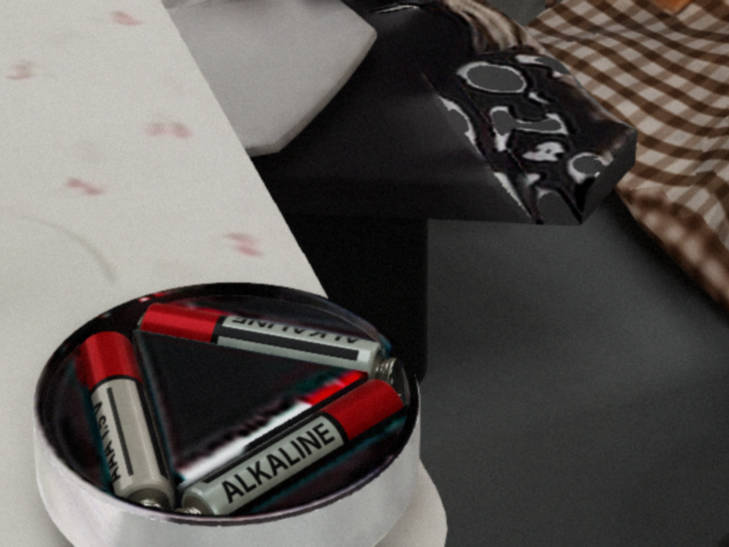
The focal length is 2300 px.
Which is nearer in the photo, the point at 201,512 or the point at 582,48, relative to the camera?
the point at 201,512

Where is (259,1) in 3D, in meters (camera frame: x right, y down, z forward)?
(-0.053, -0.137, 1.160)

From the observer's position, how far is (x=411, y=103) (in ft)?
3.722

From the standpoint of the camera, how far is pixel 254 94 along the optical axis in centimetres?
109.1

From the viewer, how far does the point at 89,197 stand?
487mm

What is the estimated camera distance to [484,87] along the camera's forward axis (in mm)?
1148

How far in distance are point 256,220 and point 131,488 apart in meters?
0.113

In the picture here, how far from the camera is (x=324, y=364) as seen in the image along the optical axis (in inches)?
16.00

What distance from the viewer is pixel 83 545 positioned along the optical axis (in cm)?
38.7

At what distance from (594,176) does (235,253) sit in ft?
2.070

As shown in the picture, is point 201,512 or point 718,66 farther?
point 718,66

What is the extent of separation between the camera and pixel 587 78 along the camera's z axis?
137.2 centimetres

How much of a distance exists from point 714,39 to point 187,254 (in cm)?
99.2

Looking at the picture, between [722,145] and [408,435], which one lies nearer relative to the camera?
[408,435]

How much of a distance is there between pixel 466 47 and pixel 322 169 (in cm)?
13.9

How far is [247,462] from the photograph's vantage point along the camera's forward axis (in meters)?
0.382

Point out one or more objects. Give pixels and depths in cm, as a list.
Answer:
- battery (113,390): 39.8 cm

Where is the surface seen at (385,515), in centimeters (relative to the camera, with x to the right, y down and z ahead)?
(0.4, 4.1, 39.0)
